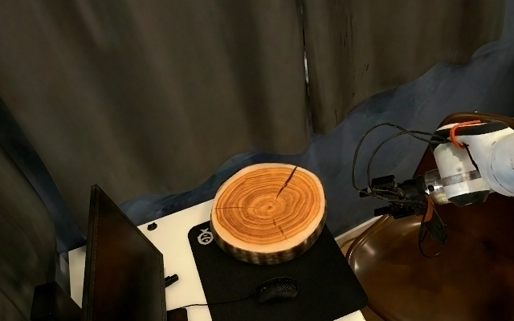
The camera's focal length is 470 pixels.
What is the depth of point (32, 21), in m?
0.96
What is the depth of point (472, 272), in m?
1.53
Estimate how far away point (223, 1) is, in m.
1.13
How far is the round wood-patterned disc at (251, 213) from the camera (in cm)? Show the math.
Physical size: about 34.8 cm
Edges: (210, 213), (326, 213)
Size in pixels = 326 - 210 = 116 px
Distance from the camera = focal length * physical size / size in pixels = 470 * 34.8 / 116 = 141.0 cm
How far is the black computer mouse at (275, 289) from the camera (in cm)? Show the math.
Physical size: about 11.8 cm
Edges: (255, 293), (297, 285)
Size in pixels = sqrt((297 - 255)^2 + (293 - 285)^2) = 43 px
Distance from the camera = focal length * physical size / size in pixels = 470 * 11.8 / 43 = 129.0 cm
